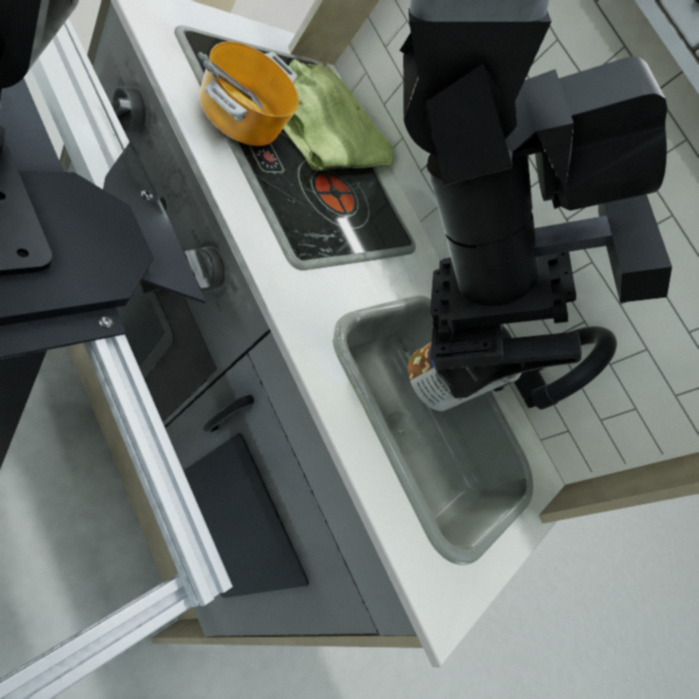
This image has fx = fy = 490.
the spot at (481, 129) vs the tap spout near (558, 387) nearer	the spot at (481, 129)
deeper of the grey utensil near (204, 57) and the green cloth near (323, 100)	the green cloth
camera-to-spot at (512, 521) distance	46cm
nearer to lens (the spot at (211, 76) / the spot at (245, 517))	the spot at (211, 76)
